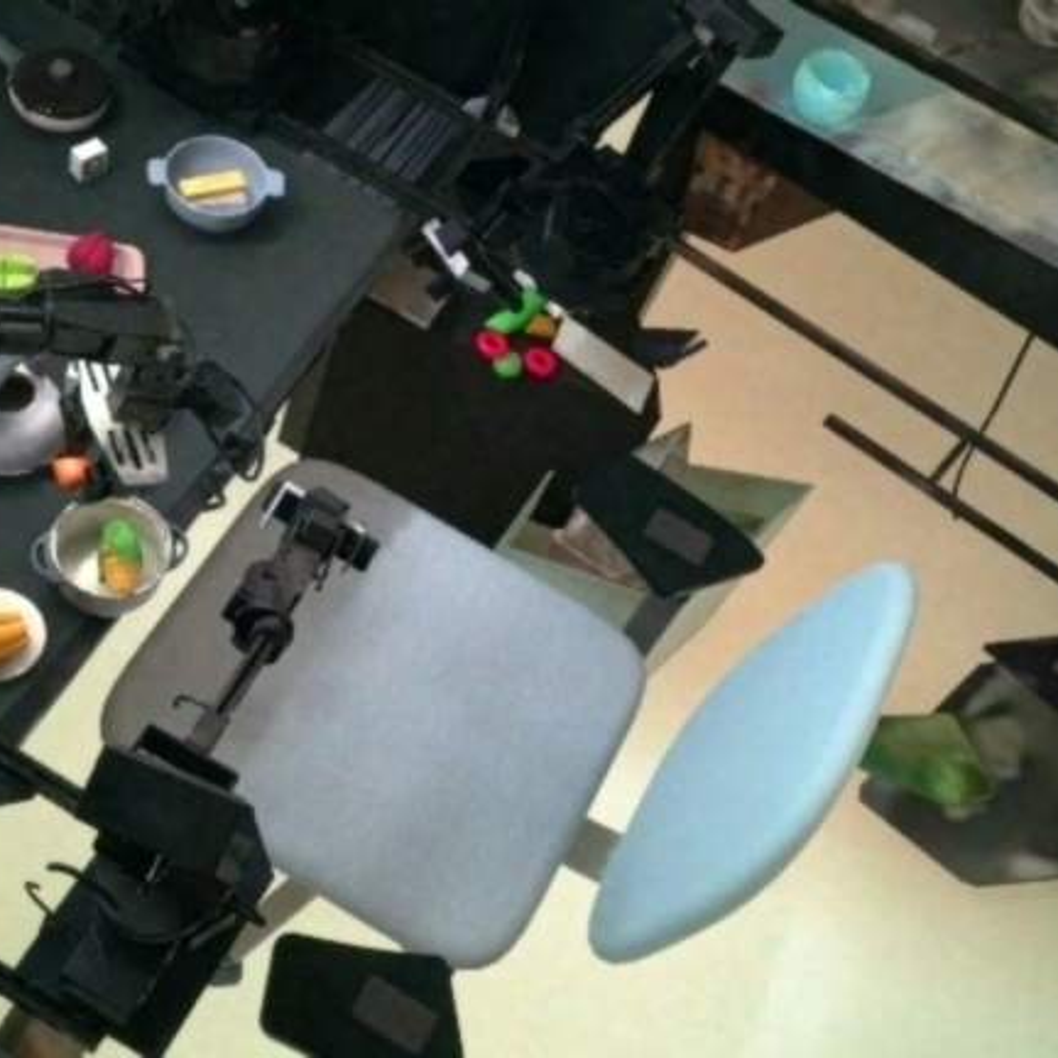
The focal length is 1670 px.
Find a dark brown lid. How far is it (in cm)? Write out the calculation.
Location: (45, 84)
Edge pixels: (9, 83), (110, 83)
Span in pixels = 110 − 9 = 101 px
Physical span ≈ 11.4 cm
Distance from the camera = focal length × physical span ÷ span in pixels = 1670 × 11.4 ÷ 101 = 188.5 cm
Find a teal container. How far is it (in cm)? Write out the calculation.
Location: (833, 91)
Edge pixels: (813, 120), (847, 52)
Span in pixels = √((847 − 813)² + (120 − 52)²) = 76 px
Physical span ≈ 10.7 cm
Distance from the camera = focal length × physical span ÷ span in pixels = 1670 × 10.7 ÷ 76 = 235.1 cm
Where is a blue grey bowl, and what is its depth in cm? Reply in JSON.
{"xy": [219, 155], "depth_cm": 194.2}
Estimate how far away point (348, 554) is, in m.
1.456
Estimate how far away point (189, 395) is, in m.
1.472
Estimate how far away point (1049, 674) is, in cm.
269.9
